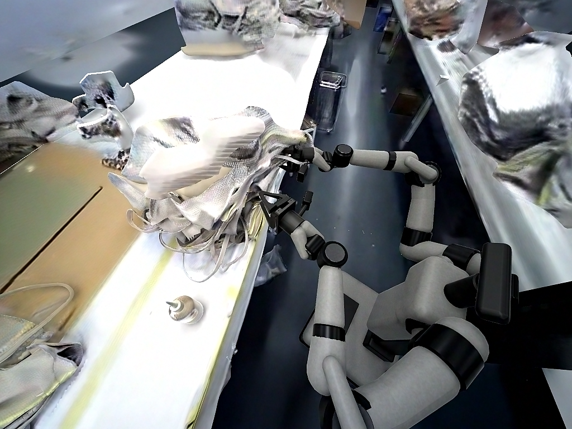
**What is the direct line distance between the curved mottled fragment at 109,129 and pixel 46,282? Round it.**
about 72cm

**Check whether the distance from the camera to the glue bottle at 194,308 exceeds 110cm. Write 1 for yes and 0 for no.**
0

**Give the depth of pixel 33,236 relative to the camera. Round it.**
about 67cm

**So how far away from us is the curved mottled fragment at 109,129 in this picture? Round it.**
about 95cm

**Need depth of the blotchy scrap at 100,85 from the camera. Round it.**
about 100cm

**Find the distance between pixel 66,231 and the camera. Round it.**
about 69cm

